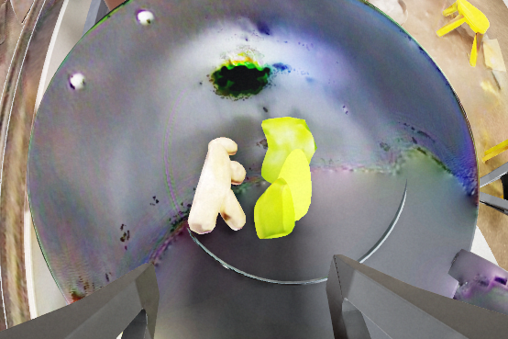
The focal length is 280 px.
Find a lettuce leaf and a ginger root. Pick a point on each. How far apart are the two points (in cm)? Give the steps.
Lettuce leaf: pixel (278, 133), depth ~ 27.6 cm
Ginger root: pixel (211, 181), depth ~ 23.9 cm
Offset across the image ~ 8.0 cm
Depth offset = 27.6 - 23.9 = 3.7 cm
Straight-line distance = sqrt(offset across the image**2 + depth offset**2) = sqrt(8.0**2 + 3.7**2) = 8.8 cm
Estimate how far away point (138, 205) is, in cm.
24.0
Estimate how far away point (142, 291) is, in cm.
7.1
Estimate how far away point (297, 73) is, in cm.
27.2
